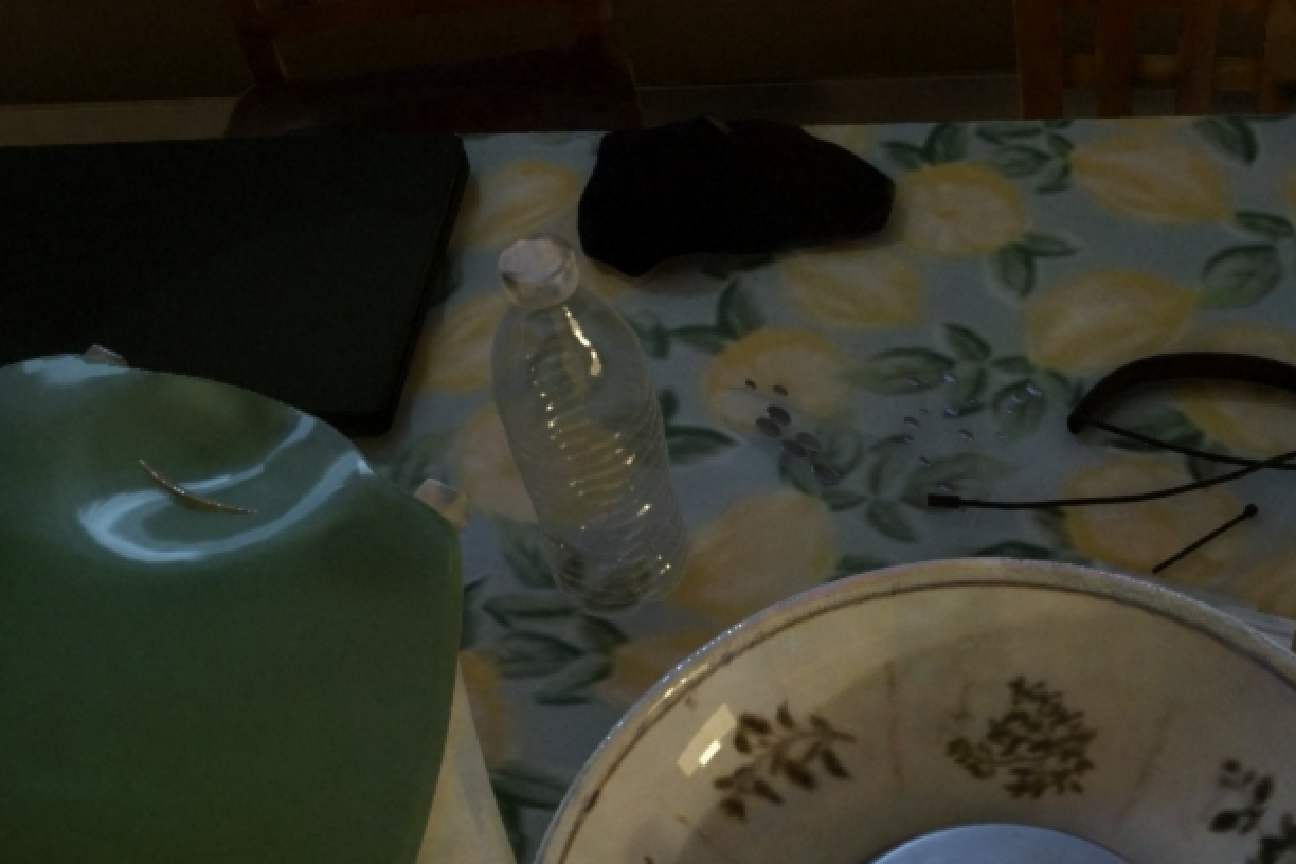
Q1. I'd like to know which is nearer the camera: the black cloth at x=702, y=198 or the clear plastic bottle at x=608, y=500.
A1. It looks like the clear plastic bottle is nearer.

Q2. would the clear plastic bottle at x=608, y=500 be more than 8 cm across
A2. No.

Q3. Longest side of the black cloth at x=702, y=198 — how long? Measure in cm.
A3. I'd put the black cloth at x=702, y=198 at 15.8 cm.

